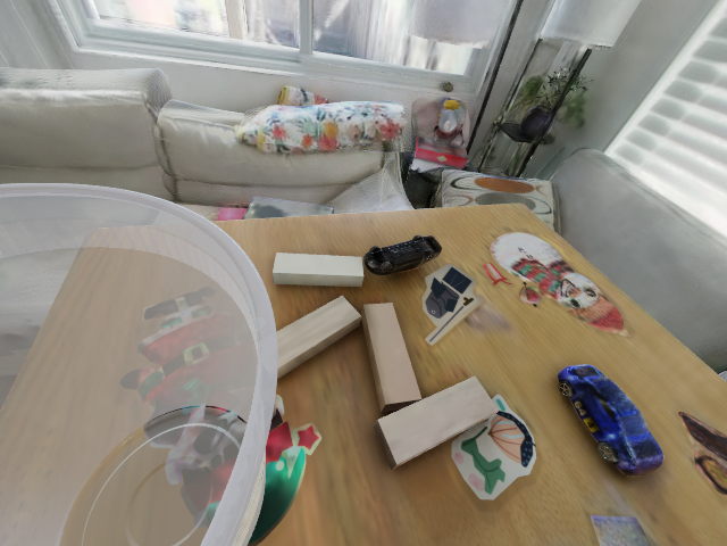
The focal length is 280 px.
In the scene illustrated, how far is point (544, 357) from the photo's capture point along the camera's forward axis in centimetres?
23.1

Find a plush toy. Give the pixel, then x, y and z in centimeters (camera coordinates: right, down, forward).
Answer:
[449, 117], at (39.4, -71.2, 129.7)

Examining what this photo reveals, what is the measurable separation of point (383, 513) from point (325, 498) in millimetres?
31

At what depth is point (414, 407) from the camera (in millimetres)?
173

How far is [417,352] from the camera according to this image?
8.54 inches

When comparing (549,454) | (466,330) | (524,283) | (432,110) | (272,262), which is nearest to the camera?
(549,454)

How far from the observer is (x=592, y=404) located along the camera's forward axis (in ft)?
0.624

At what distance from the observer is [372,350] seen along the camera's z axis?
0.655 ft

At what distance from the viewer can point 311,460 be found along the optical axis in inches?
6.29

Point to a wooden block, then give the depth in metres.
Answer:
(343, 320), 0.209 metres

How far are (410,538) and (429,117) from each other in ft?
5.170

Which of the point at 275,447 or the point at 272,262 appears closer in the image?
the point at 275,447

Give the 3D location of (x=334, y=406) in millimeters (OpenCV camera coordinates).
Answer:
(-19, 86, 181)

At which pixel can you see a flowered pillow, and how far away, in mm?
[352,133], 1176 mm

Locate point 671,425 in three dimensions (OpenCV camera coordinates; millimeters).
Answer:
(225, 111, 206)

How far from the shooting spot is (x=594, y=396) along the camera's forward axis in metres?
0.190

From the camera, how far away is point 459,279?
279 mm

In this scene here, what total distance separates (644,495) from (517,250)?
22.3 centimetres

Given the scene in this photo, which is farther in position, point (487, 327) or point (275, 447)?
point (487, 327)

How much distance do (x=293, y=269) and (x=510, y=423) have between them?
0.638ft
